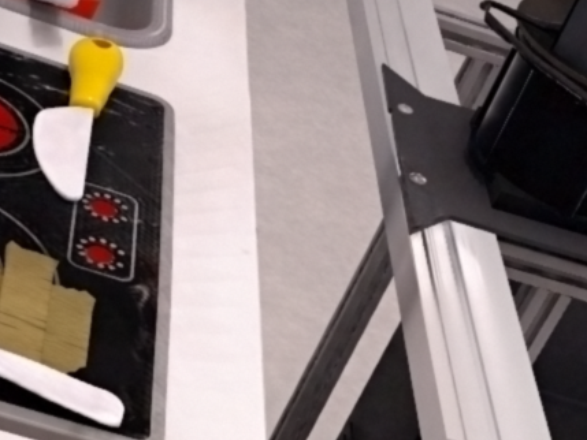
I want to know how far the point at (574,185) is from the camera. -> It's about 32.4 in away.
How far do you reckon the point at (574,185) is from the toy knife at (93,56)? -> That's roughly 9.5 in.
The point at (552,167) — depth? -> Looks like 32.4 in.
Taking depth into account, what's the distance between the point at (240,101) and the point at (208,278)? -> About 6.9 in, straight-line.
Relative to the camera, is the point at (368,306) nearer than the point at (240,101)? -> no
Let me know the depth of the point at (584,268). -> I'd say 34.1 in.
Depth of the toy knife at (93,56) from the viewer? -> Its depth is about 32.5 in.
